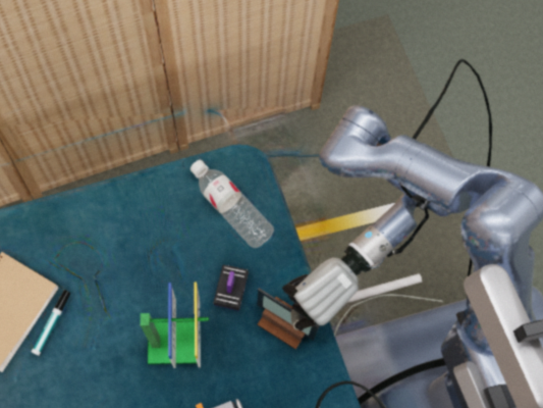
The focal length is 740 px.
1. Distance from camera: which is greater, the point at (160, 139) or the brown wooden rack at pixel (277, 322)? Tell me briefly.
Probably the point at (160, 139).
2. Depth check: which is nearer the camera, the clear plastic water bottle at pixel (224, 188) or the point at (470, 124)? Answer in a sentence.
The clear plastic water bottle at pixel (224, 188) is closest.
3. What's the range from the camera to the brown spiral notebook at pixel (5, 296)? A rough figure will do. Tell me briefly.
Roughly 5 ft from the viewpoint.
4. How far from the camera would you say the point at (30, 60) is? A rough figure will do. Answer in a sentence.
It's about 6 ft away.
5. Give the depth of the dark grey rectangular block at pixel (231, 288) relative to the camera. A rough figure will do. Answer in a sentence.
I'd say 5 ft.
